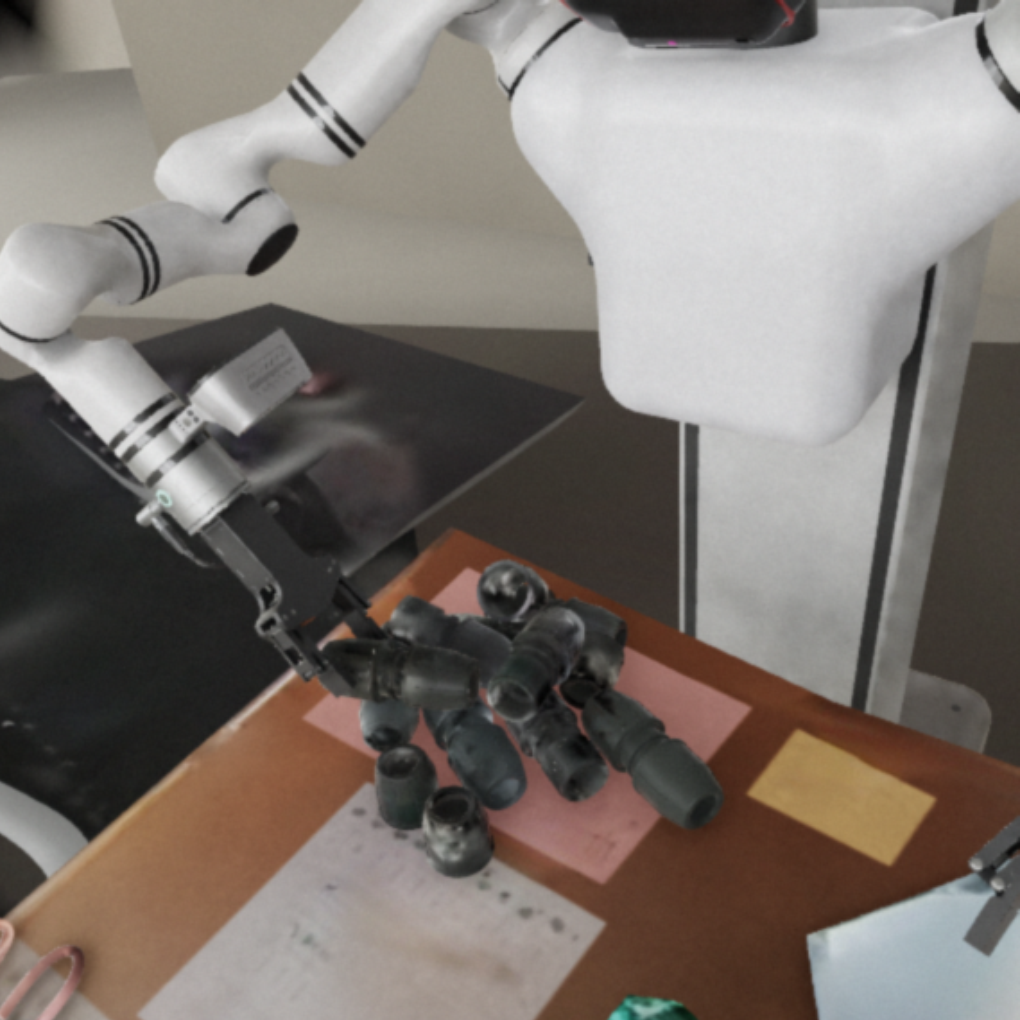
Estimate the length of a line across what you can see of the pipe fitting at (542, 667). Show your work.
Physical size: about 4.6 cm
Opposite edges: (511, 642), (559, 682)
Apparent size = sqrt((559 - 511)^2 + (682 - 642)^2) = 62 px
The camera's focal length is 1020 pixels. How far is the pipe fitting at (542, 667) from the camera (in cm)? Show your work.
Depth = focal length * physical size / apparent size = 1020 * 4.6 / 62 = 75.7 cm
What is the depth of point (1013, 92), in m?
0.564
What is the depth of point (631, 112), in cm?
67.0
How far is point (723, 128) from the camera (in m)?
0.639
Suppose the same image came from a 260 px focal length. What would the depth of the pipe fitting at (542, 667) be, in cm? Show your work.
Depth = focal length * physical size / apparent size = 260 * 4.6 / 62 = 19.3 cm
